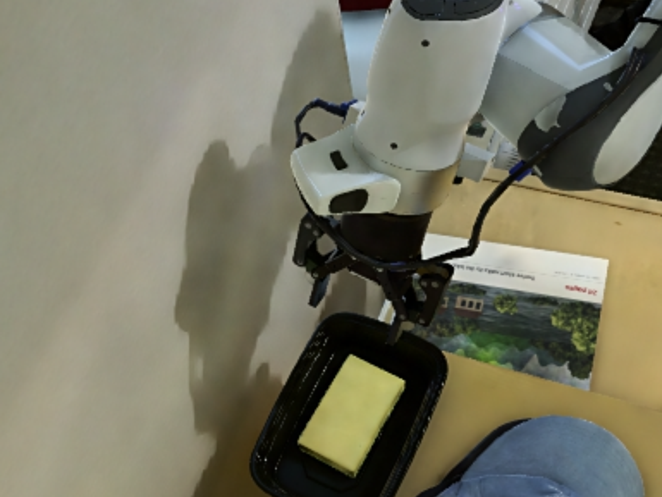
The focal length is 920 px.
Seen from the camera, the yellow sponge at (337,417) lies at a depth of 96.5 cm.
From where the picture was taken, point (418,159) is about 70.9 cm away.
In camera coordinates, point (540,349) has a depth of 104.6 cm.
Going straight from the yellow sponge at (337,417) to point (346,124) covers 31.4 cm.
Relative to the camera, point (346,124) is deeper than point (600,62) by 17.2 cm.
